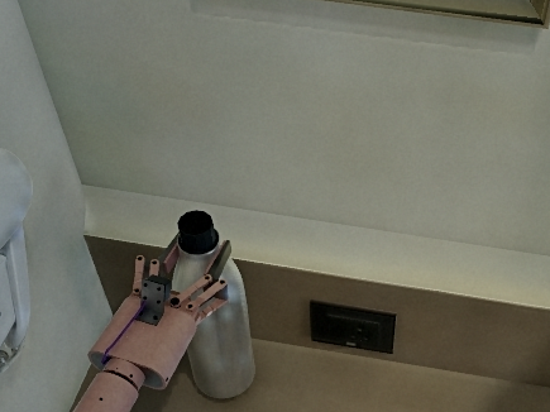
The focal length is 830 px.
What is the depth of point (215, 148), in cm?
100.9
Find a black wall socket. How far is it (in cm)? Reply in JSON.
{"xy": [374, 321], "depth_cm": 115.8}
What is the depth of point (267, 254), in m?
1.11
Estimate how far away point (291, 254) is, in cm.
111.0
